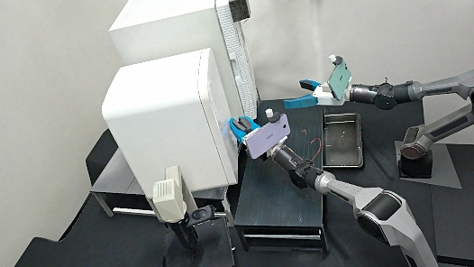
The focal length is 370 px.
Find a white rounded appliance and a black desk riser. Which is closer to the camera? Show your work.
White rounded appliance: at (178, 92), depth ≈ 94.7 cm
Black desk riser: at (264, 200), depth ≈ 109.7 cm
Depths: 94.7 < 109.7
Answer: white rounded appliance
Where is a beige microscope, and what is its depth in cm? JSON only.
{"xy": [204, 258], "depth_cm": 95.8}
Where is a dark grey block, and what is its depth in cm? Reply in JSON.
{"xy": [241, 11], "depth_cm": 110.3}
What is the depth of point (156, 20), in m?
1.110
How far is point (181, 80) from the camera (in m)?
0.977
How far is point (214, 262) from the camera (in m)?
0.943
